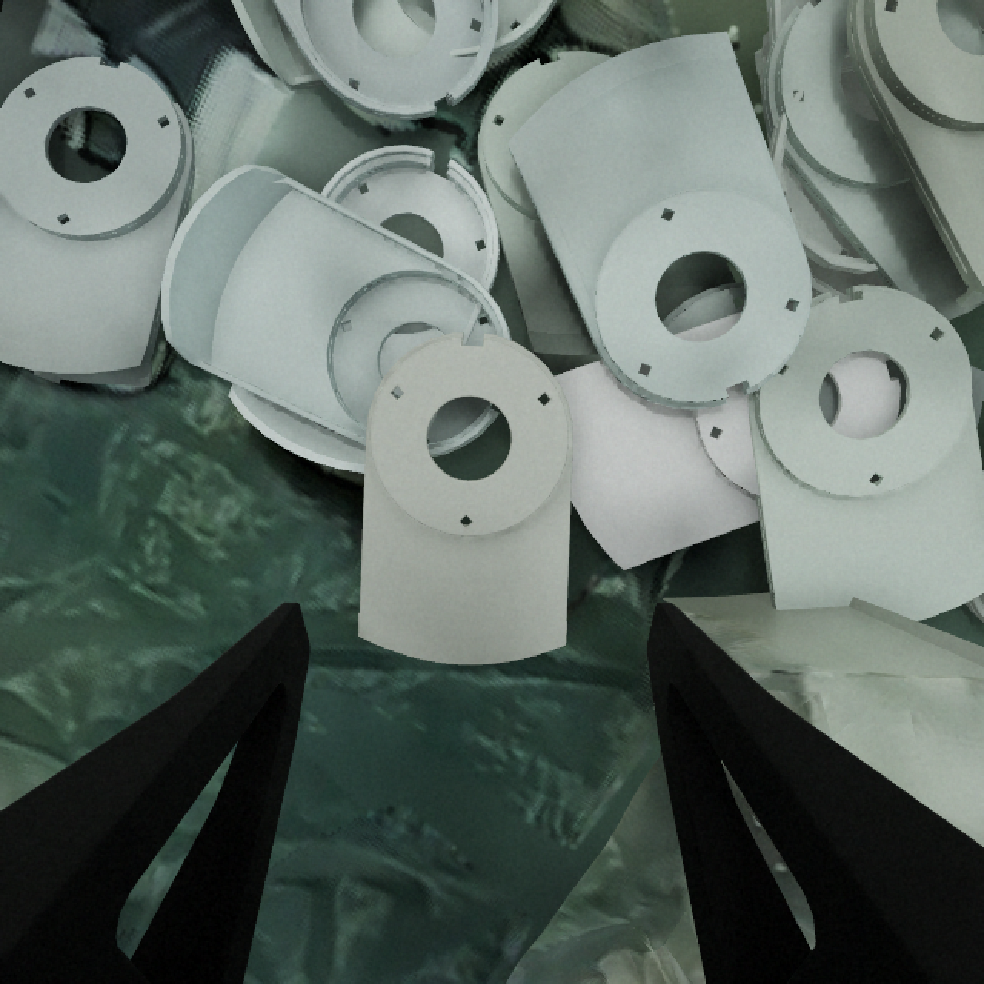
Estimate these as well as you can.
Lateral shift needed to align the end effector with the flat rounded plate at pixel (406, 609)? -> 2.1 cm left
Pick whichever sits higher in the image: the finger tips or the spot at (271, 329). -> The spot at (271, 329)
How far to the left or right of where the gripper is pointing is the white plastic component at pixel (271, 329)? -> 5.8 cm left
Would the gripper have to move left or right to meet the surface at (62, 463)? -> Left
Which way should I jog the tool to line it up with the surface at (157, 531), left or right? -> Left
